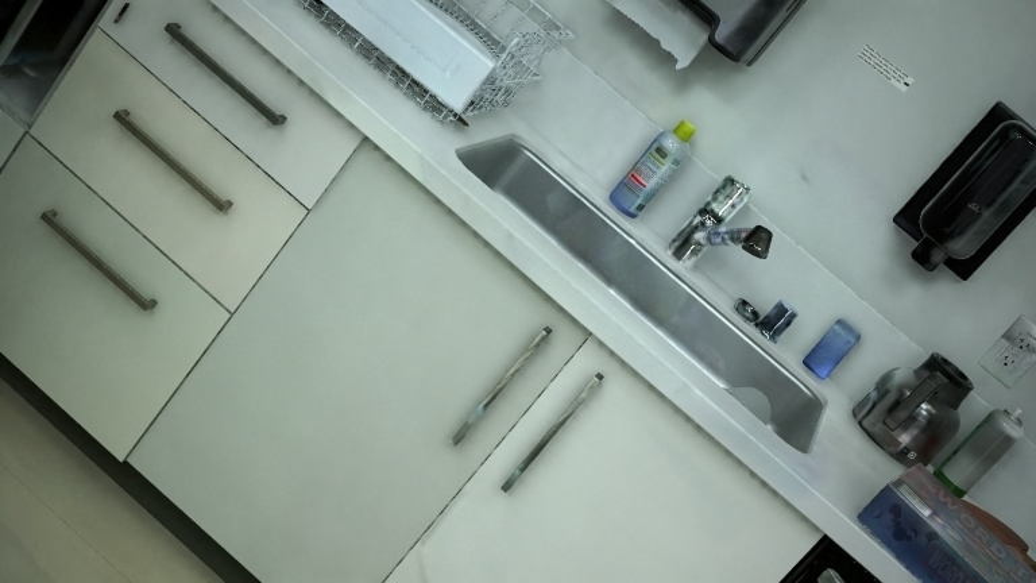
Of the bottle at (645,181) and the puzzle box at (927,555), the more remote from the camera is the bottle.
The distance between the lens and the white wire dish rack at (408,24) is 2.48 m.
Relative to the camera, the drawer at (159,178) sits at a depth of 2.49 m.
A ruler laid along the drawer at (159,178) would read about 0.45 m.
